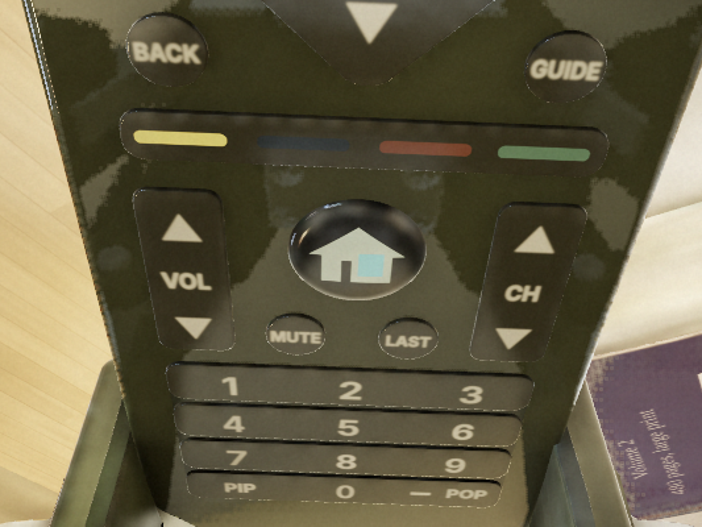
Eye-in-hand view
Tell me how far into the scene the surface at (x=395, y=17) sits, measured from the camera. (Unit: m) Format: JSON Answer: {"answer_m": 0.065}
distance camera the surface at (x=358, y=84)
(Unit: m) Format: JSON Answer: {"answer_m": 0.069}
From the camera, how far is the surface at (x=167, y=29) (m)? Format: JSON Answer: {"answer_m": 0.066}
